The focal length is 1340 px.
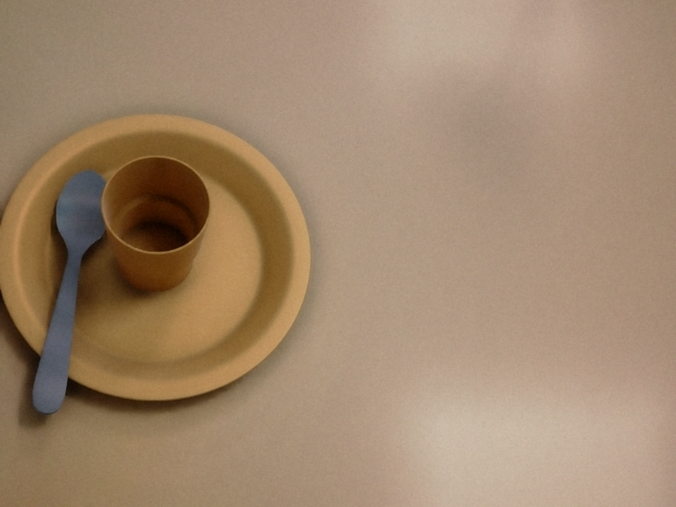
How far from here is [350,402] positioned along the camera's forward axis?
0.712 meters

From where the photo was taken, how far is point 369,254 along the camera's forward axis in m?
0.747

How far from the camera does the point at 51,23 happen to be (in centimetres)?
77.5

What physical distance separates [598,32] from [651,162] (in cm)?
9.3

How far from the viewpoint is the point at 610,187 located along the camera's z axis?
2.585 feet

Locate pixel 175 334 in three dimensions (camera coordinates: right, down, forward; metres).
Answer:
(-0.086, 0.043, 0.708)

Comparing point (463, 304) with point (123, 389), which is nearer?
point (123, 389)

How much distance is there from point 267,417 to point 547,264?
186 mm

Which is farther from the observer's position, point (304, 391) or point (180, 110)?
point (180, 110)

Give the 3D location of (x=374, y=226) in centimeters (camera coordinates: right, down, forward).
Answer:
(2.1, -1.5, 75.5)

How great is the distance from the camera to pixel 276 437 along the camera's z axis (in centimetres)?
69.8

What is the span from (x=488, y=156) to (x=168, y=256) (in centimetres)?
22.1

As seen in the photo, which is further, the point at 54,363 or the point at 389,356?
the point at 389,356

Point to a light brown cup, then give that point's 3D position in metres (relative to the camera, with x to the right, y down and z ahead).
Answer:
(139, 200), at (-0.104, -0.028, 0.703)

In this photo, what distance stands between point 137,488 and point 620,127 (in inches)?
14.13

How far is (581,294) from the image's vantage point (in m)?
0.758

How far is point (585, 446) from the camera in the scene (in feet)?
2.369

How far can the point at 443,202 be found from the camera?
0.767 m

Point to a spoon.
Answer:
(84,209)
